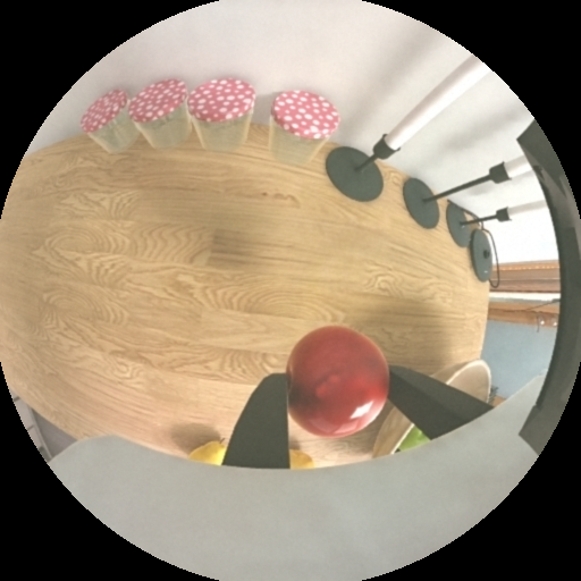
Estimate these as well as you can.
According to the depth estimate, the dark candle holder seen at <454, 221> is 0.346 meters from the camera.
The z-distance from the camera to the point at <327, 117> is 0.187 meters.
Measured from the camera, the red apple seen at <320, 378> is 0.104 meters away.
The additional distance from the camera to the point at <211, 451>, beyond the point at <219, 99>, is 0.058 meters.
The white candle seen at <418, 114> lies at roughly 0.132 meters from the camera.
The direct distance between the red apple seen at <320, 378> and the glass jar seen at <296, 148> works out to 0.255 meters.
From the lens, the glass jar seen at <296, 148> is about 0.218 meters away.
